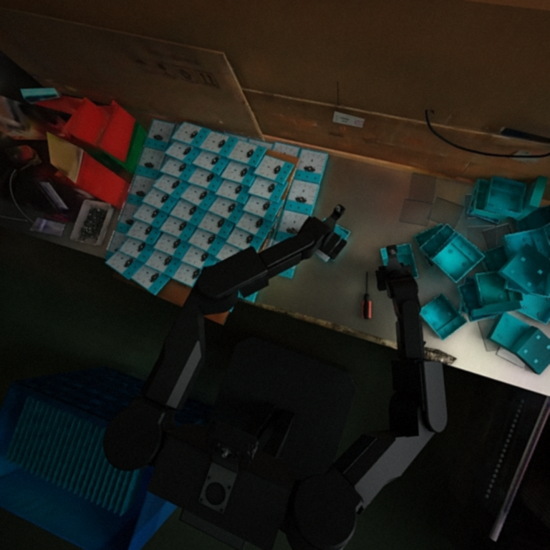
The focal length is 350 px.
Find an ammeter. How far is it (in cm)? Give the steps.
Location: (148, 154)
Opposite edges: (145, 176), (154, 147)
Size in the image = sqrt((154 - 145)^2 + (176 - 147)^2) = 30 px
Actual size: about 11.3 cm
Distance = focal length * actual size / size in the image = 350 * 11.3 / 30 = 131.8 cm
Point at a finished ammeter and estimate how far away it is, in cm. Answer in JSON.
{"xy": [133, 233], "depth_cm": 123.3}
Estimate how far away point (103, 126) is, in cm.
129.8
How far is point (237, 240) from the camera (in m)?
1.17
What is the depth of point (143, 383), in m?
1.97
